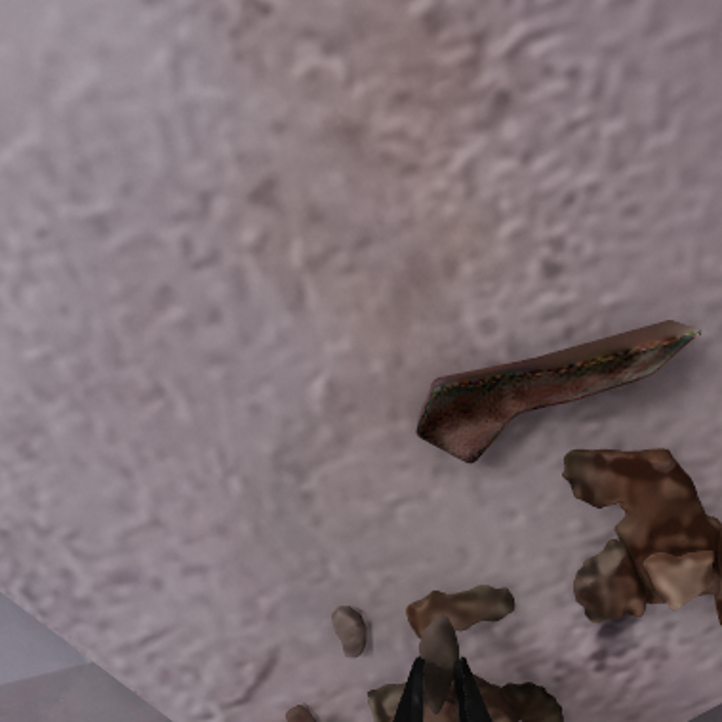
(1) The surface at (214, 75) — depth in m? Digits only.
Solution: 0.119
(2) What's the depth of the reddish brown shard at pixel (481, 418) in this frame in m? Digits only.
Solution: 0.116
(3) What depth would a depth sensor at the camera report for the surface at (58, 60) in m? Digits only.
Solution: 0.123
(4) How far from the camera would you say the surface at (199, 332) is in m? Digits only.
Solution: 0.132
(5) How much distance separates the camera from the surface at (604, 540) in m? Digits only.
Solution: 0.128
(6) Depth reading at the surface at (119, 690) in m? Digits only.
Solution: 0.174
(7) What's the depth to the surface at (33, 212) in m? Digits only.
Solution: 0.131
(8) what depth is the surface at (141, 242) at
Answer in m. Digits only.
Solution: 0.129
